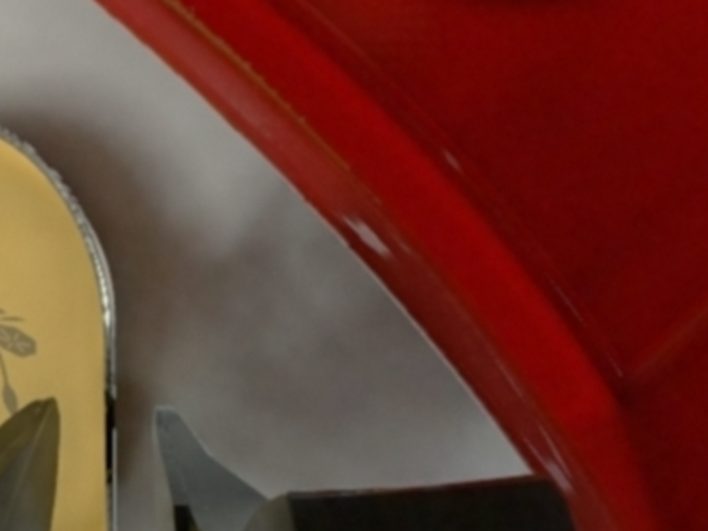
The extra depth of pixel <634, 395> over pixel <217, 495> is 5.3 centimetres.
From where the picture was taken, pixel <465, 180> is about 13.4 centimetres away.
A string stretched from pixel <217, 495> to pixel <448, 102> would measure 9.5 centimetres.
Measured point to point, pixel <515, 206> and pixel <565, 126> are 2.2 centimetres apart.
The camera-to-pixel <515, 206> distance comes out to 13.4 centimetres.
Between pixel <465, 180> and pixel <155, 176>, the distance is 7.4 centimetres.
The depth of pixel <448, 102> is 13.3 centimetres.
